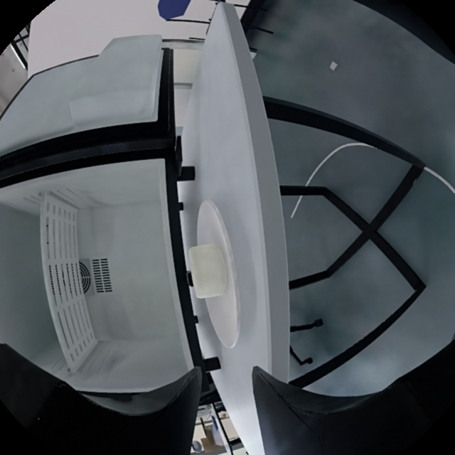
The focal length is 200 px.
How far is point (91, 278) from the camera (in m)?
0.408
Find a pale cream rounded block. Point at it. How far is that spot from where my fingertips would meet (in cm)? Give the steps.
Where the fingertips would meet: pixel (226, 365), depth: about 9.9 cm
Pale cream rounded block: pixel (208, 272), depth: about 17.6 cm
Forward = object depth - fingertip depth = 17.6 - 9.9 = 7.7 cm
Right of the fingertips: about -1.7 cm
Down from the fingertips: about -4.2 cm
Distance = sqrt(forward^2 + right^2 + down^2) = sqrt(7.7^2 + (-1.7)^2 + (-4.2)^2) = 8.9 cm
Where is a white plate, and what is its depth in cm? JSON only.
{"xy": [223, 323], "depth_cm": 19.9}
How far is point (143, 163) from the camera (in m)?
0.282
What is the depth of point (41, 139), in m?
0.190
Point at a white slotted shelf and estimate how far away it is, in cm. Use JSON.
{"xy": [64, 261], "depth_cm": 32.6}
